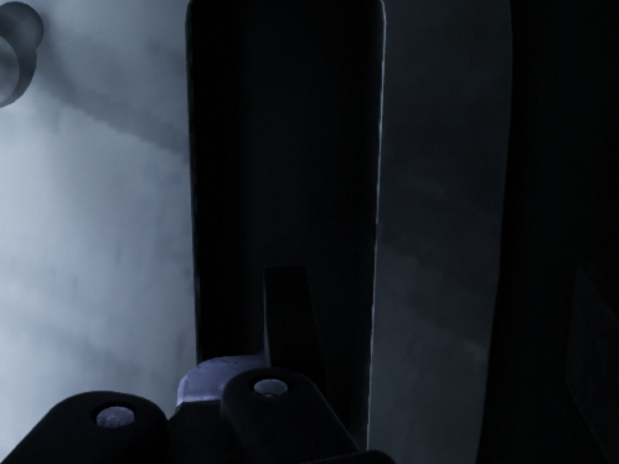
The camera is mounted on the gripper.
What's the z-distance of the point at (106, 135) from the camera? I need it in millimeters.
approx. 153 mm

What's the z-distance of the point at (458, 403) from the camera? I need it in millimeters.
approx. 175 mm

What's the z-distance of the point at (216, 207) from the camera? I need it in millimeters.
approx. 180 mm

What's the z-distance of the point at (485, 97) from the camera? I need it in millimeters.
approx. 156 mm

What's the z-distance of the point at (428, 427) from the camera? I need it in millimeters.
approx. 176 mm

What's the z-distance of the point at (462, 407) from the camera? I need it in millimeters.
approx. 175 mm

